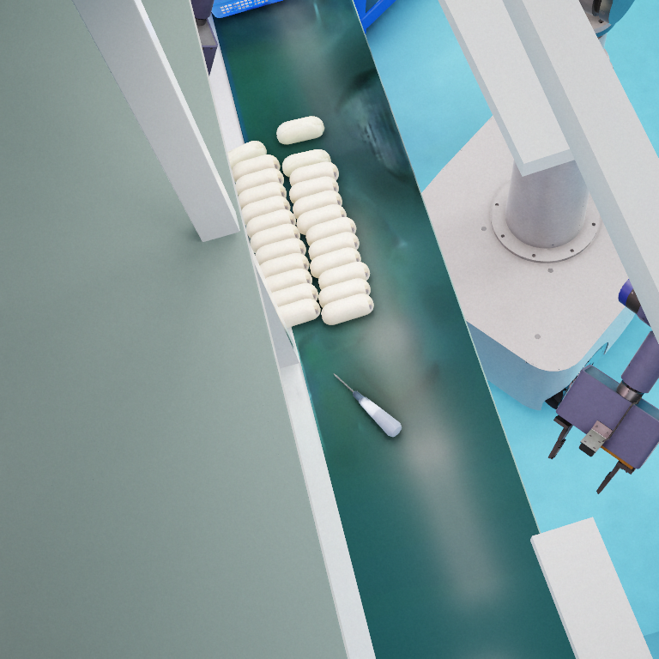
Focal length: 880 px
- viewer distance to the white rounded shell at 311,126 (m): 1.7
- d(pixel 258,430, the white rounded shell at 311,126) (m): 0.9
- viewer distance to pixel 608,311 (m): 2.0
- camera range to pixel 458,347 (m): 1.5
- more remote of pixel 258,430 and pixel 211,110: pixel 211,110
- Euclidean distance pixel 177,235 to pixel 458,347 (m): 0.6
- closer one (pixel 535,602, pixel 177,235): pixel 177,235
